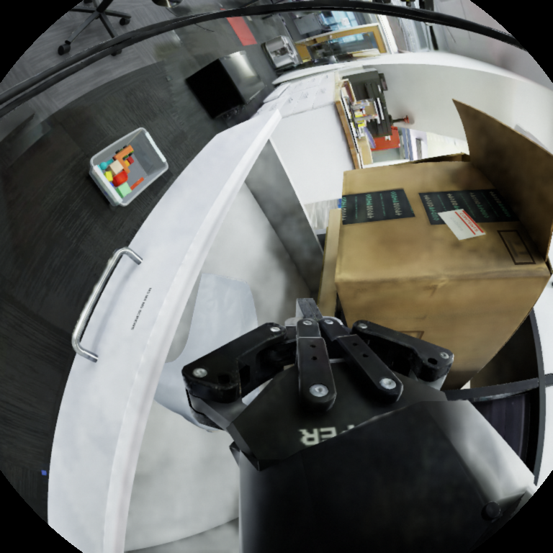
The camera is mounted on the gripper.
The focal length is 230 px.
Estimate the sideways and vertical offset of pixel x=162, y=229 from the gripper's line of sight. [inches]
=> 5.2 in left; 2.3 in up.
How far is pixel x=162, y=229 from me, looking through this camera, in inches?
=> ~8.5 in.
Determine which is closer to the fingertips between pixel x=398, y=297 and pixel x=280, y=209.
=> Pixel x=398, y=297.
